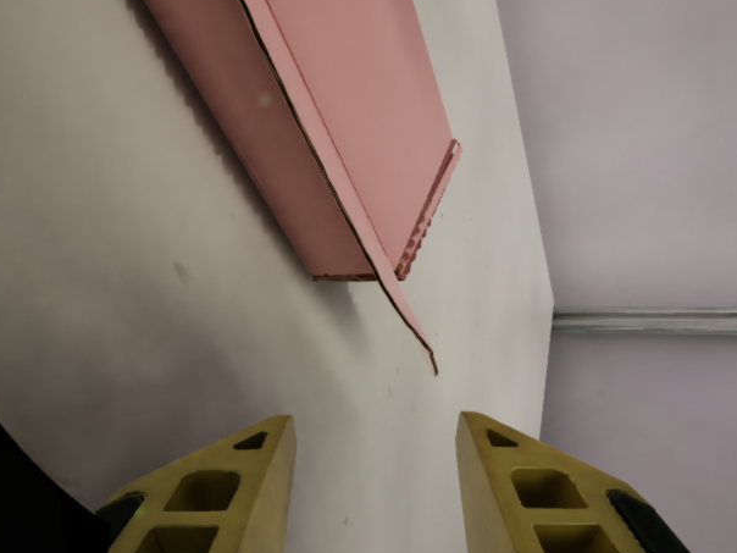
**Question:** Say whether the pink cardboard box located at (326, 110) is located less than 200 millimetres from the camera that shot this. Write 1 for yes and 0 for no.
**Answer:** 1

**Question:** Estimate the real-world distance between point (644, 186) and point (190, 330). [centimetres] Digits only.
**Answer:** 67.1

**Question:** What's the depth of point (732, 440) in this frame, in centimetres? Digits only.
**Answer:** 58.7

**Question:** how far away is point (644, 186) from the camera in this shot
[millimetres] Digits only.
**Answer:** 629

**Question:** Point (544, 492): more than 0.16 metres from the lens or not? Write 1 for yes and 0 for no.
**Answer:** 0

